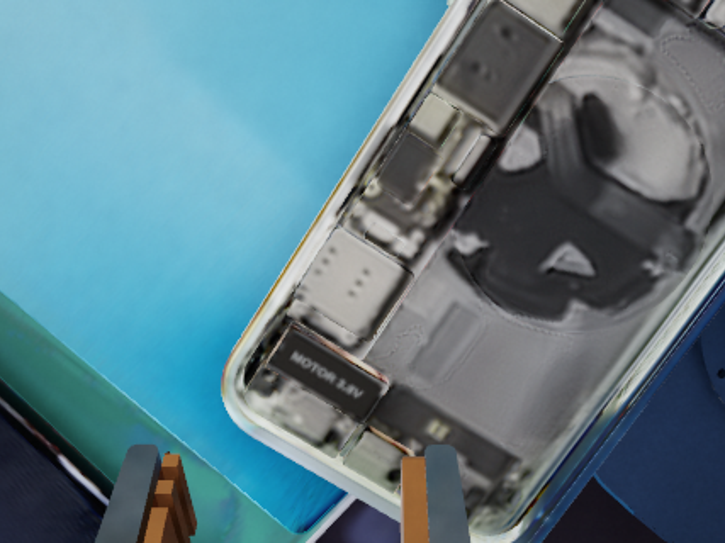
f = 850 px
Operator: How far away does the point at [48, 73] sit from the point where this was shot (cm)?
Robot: 15.9
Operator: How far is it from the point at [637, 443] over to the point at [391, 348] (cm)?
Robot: 67.9
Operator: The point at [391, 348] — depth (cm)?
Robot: 16.8
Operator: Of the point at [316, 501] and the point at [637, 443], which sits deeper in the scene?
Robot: point at [637, 443]
